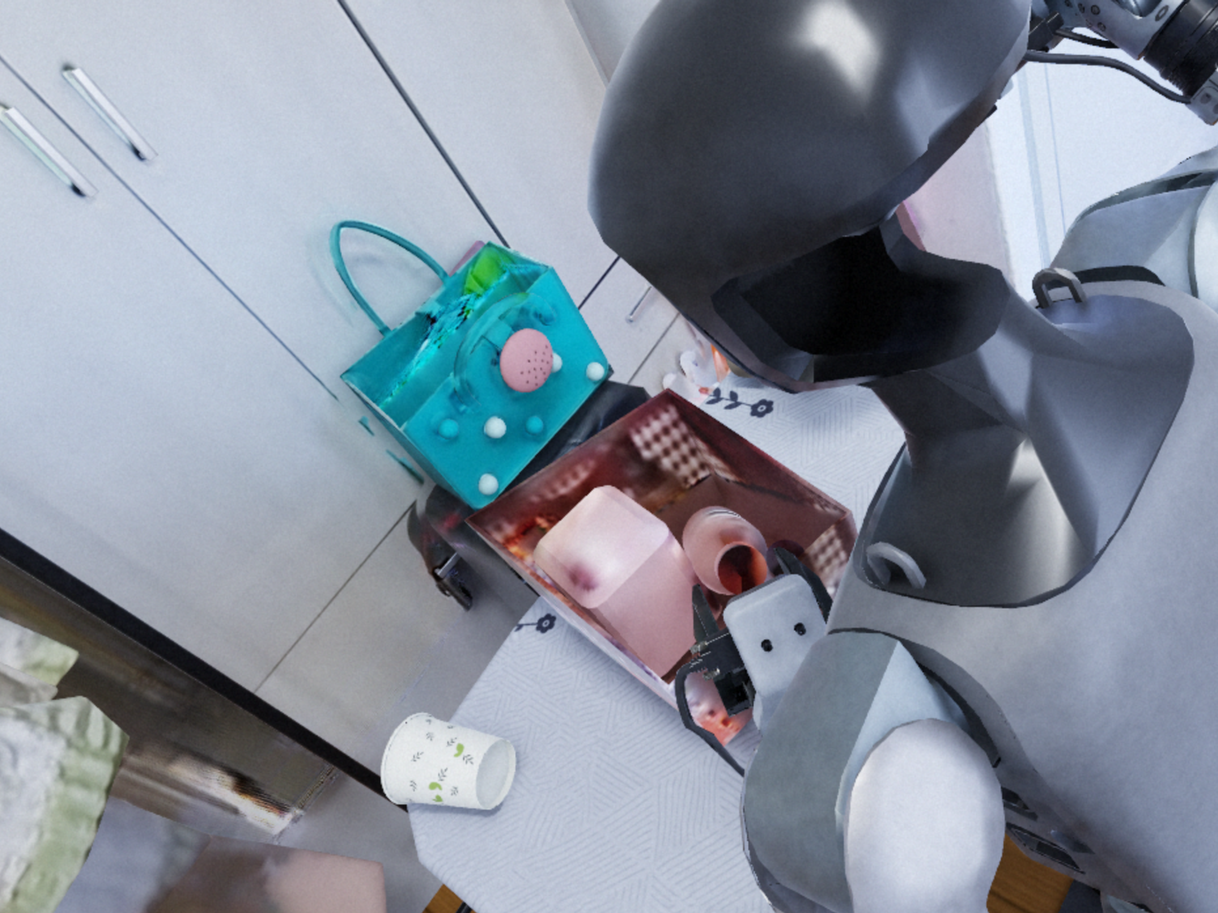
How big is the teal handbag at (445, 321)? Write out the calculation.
Real size ≈ 37.6 cm
Edge pixels: (351, 218), (551, 438)
Size in the image = sqrt((551 - 351)^2 + (438 - 218)^2) = 297 px
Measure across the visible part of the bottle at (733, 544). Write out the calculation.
Real size ≈ 5.7 cm
Edge pixels: (692, 565), (760, 532)
Size in the image = sqrt((760 - 692)^2 + (565 - 532)^2) = 76 px
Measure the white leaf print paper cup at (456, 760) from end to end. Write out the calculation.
Real size ≈ 10.0 cm
Edge pixels: (383, 756), (515, 765)
Size in the image = sqrt((515 - 383)^2 + (765 - 756)^2) = 132 px
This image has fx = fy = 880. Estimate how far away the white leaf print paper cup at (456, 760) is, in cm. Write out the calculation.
Distance = focal length * real size / size in the image = 880 * 10.0 / 132 = 66.7 cm
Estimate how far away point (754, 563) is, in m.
0.60
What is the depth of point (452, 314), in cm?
124.1
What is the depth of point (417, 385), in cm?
122.4
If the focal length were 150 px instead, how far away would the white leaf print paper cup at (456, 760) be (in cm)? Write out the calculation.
Distance = focal length * real size / size in the image = 150 * 10.0 / 132 = 11.4 cm
